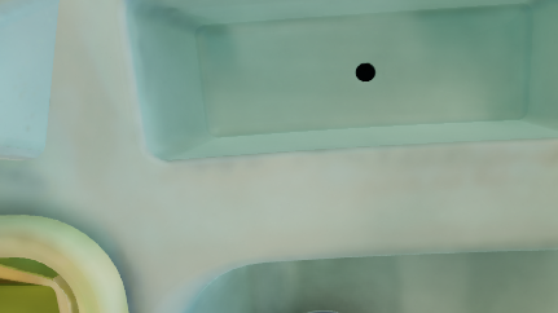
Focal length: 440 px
Is the point at 153,32 less than 23 centimetres away from where the picture was taken? Return JSON.
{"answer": true}

How far is the point at 45,86 from where the picture was taken? Use centimeters. Return JSON.
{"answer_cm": 9.7}

Is the point at 197,23 nearer to the camera than the point at 492,245, or the other way round? Return JSON.
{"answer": "point at 492,245"}

Guess how far the point at 277,212 is from the lens. Use centimeters. Return JSON.
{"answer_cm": 9.4}

From the camera, how far is the point at 536,47? Use centimeters. Return JSON.
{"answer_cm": 10.9}

Is the gap between the camera and the point at 1,175 smaller than 20 centimetres? Return JSON.
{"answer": true}

For the log: distance between the point at 277,212 and the point at 492,245? Use centimeters. Return JSON.
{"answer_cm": 4.7}

